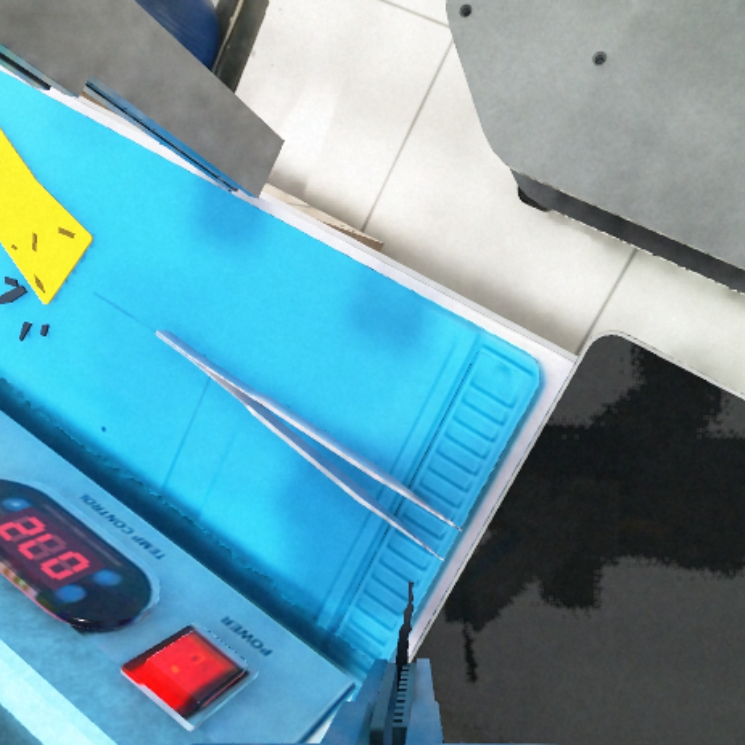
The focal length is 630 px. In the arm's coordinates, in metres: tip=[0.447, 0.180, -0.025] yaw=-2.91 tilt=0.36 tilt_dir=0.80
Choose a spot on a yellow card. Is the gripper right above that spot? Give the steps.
Yellow card: at (58, 240)
Going straight down, the gripper lands at: (436, 641)
Gap right in the image ~ -0.161 m
Gap up in the image ~ 0.142 m
Image right, in the arm's axes = (cos(yaw), sin(yaw)) = (cos(-2.91), sin(-2.91)) = (-0.973, -0.230)
Image up, in the arm's axes = (-sin(yaw), cos(yaw)) = (0.230, -0.973)
Move = gap right * image right + gap up * image up = -0.161 * (-0.973, -0.230) + 0.142 * (0.230, -0.973) = (0.189, -0.101) m
Target = tip + move = (0.447, 0.180) + (0.189, -0.101) = (0.636, 0.079) m
Distance to move = sqrt(0.189**2 + (-0.101)**2) = 0.214 m
Lined up (within 0.02 m)? 0.214 >= 0.02, so no
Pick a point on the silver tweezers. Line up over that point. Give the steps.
Silver tweezers: at (275, 427)
Going straight down, the gripper lands at: (436, 641)
Gap right in the image ~ -0.058 m
Gap up in the image ~ 0.070 m
Image right, in the arm's axes = (cos(yaw), sin(yaw)) = (cos(-2.91), sin(-2.91)) = (-0.973, -0.230)
Image up, in the arm's axes = (-sin(yaw), cos(yaw)) = (0.230, -0.973)
Move = gap right * image right + gap up * image up = -0.058 * (-0.973, -0.230) + 0.070 * (0.230, -0.973) = (0.073, -0.055) m
Target = tip + move = (0.447, 0.180) + (0.073, -0.055) = (0.520, 0.125) m
Distance to move = sqrt(0.073**2 + (-0.055)**2) = 0.091 m
Lined up to begin with (within 0.02 m)? 0.091 >= 0.02, so no
